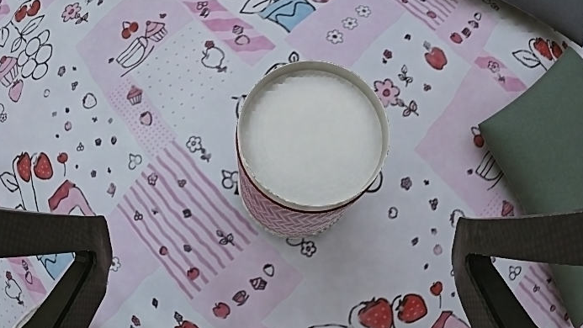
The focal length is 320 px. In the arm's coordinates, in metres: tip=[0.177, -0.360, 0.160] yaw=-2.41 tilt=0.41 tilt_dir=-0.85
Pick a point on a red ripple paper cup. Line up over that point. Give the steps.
Red ripple paper cup: pixel (332, 143)
Going straight down, the gripper lands at: (281, 234)
Gap right in the picture ≈ 0.021 m
Gap up in the picture ≈ 0.038 m
Picture right, in the arm's axes = (cos(yaw), sin(yaw)) = (cos(-2.41), sin(-2.41)) = (-0.744, -0.668)
Picture up, in the arm's axes = (-sin(yaw), cos(yaw)) = (0.668, -0.744)
Move = gap right × picture right + gap up × picture up = 0.021 × (-0.744, -0.668) + 0.038 × (0.668, -0.744) = (0.010, -0.042) m
New position = tip + move = (0.177, -0.360) + (0.010, -0.042) = (0.187, -0.402) m
Distance to move = √(0.010² + (-0.042)²) = 0.043 m
Lined up already (within 0.02 m)? 0.043 ≥ 0.02, so no
